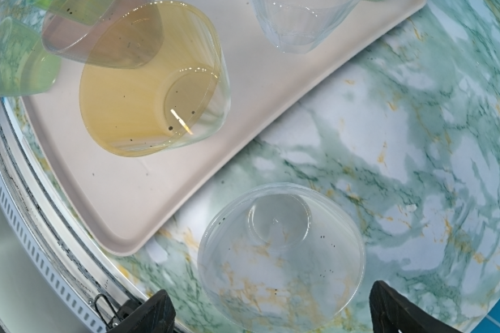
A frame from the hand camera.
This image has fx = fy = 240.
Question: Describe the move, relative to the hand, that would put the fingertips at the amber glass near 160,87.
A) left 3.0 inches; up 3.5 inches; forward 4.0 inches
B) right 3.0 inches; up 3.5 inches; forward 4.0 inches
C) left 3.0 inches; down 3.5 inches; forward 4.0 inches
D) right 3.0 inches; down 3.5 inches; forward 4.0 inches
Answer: A

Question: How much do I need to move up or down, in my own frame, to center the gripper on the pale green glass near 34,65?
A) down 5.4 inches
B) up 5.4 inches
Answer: B

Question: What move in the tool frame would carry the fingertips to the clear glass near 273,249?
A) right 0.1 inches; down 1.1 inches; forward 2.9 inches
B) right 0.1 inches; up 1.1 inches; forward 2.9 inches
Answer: A

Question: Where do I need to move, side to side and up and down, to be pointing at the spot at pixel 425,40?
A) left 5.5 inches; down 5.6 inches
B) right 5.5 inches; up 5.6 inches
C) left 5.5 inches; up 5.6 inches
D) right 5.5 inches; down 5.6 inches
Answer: B

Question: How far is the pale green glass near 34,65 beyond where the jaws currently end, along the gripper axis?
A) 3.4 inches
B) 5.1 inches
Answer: A

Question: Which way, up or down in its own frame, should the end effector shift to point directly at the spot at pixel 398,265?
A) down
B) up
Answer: A

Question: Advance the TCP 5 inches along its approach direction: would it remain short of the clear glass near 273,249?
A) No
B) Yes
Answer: A

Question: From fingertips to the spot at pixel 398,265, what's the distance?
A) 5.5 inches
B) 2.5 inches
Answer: A

